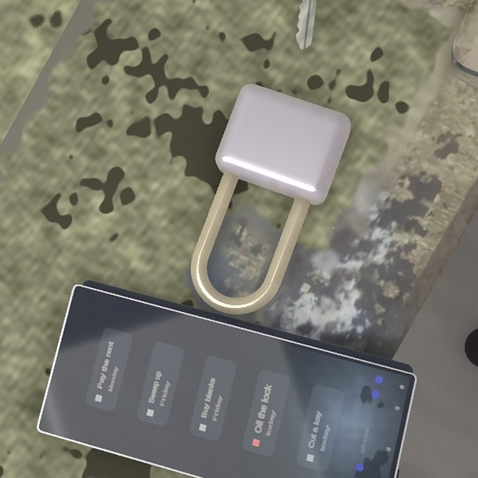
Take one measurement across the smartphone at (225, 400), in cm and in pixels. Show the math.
Actual size ≈ 17.0 cm
Endpoints: (54, 355), (402, 447)
Size in the image = √((402 - 54)² + (447 - 355)²) = 360 px
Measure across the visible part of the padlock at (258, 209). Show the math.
Actual size ≈ 11.1 cm
Endpoints: (221, 311), (299, 98)
Size in the image = √((299 - 221)² + (311 - 98)²) = 227 px
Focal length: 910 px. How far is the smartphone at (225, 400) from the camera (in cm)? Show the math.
Depth = focal length · actual size / size in the image = 910 · 17.0 / 360 = 43.0 cm
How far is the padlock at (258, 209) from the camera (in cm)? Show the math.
Depth = focal length · actual size / size in the image = 910 · 11.1 / 227 = 44.5 cm
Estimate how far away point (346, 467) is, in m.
0.42
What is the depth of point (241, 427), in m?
0.43
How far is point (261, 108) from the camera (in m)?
0.45
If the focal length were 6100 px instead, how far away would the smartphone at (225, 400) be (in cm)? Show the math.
Depth = focal length · actual size / size in the image = 6100 · 17.0 / 360 = 288.1 cm
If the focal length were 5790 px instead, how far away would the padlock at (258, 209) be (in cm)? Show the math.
Depth = focal length · actual size / size in the image = 5790 · 11.1 / 227 = 283.1 cm
